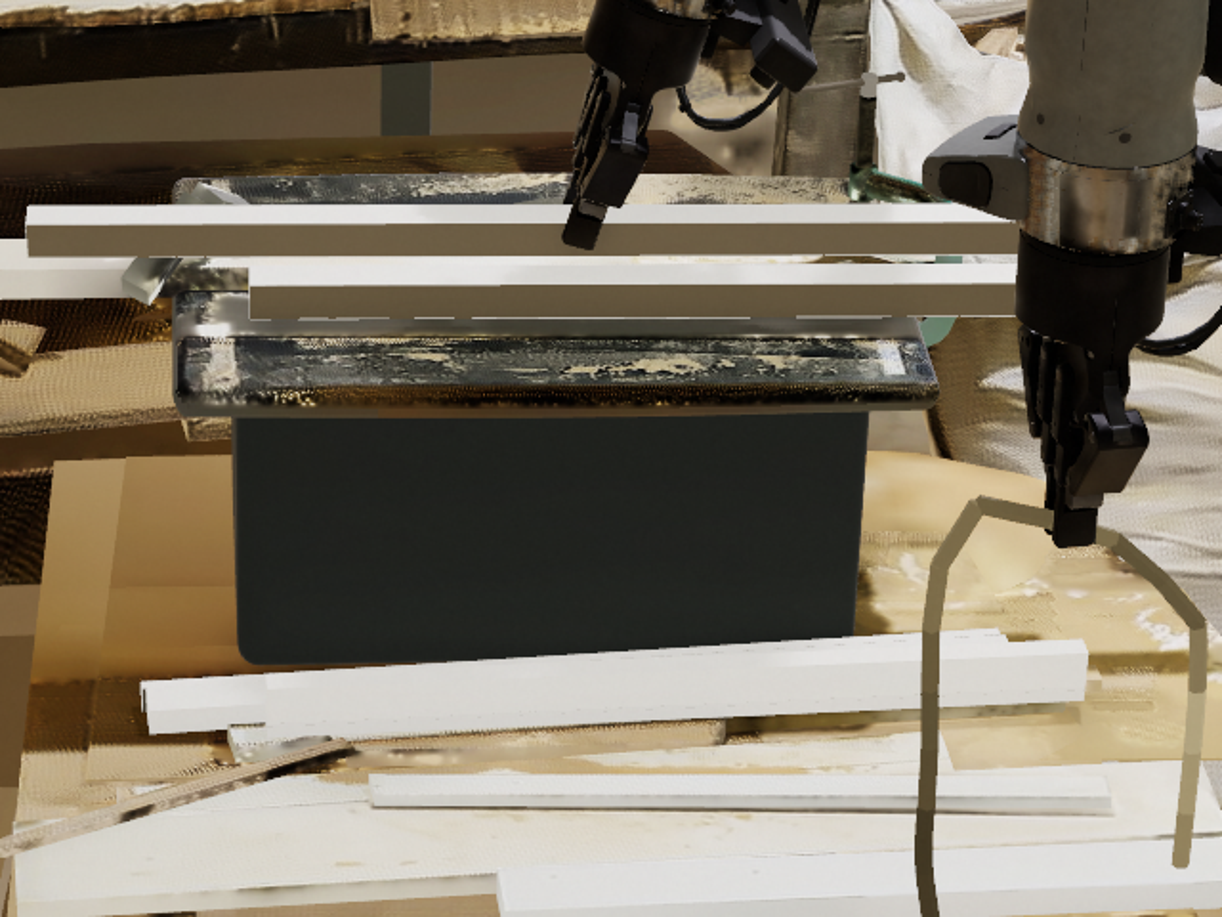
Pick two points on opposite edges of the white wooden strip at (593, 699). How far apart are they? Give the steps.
Physical size ≈ 4.1 cm
Opposite edges: (592, 661), (595, 722)
Size in pixels = √((595 − 592)² + (722 − 661)²) = 61 px
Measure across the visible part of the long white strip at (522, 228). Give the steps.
Physical size ≈ 3.3 cm
Opposite edges: (522, 204), (522, 255)
Size in pixels = 255 − 204 = 51 px
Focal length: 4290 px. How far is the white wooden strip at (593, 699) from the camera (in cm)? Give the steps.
Distance = focal length × physical size ÷ size in pixels = 4290 × 4.1 ÷ 61 = 288.3 cm
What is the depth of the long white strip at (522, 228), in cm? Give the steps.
Distance = focal length × physical size ÷ size in pixels = 4290 × 3.3 ÷ 51 = 277.6 cm
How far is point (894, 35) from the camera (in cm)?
382.6
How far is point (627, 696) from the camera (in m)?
2.841
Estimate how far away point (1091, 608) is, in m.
3.030
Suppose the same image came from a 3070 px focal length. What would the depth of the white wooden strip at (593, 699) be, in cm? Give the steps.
Distance = focal length × physical size ÷ size in pixels = 3070 × 4.1 ÷ 61 = 206.3 cm
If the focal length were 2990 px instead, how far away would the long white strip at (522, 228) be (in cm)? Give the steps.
Distance = focal length × physical size ÷ size in pixels = 2990 × 3.3 ÷ 51 = 193.5 cm
